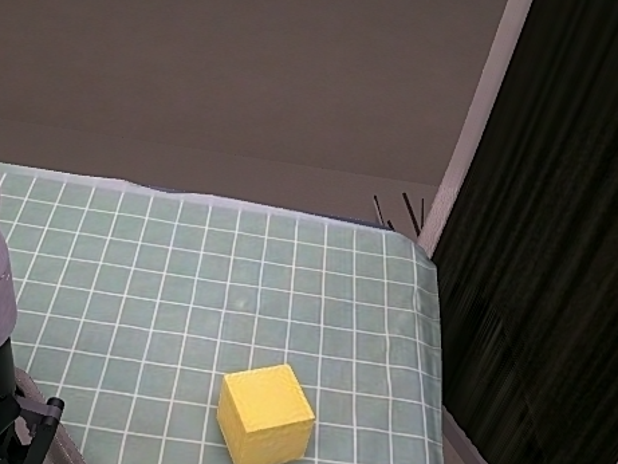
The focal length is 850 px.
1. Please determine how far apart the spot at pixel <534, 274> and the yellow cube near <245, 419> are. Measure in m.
The distance is about 0.7 meters.
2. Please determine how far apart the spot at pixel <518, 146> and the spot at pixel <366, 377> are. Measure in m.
The distance is about 0.6 meters.
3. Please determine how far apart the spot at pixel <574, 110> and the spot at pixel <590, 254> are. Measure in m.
The distance is about 0.2 meters.
